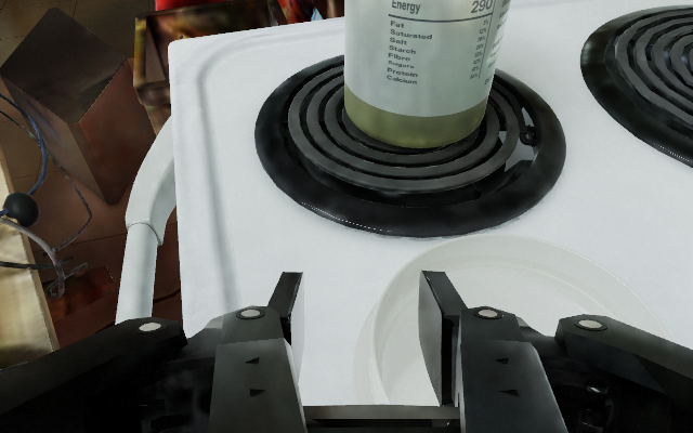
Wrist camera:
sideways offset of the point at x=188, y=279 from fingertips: 7.7cm to the left
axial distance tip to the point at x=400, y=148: 15.2cm
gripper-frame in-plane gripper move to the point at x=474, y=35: 5.6cm to the right, 9.4cm up
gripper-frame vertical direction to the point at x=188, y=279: down
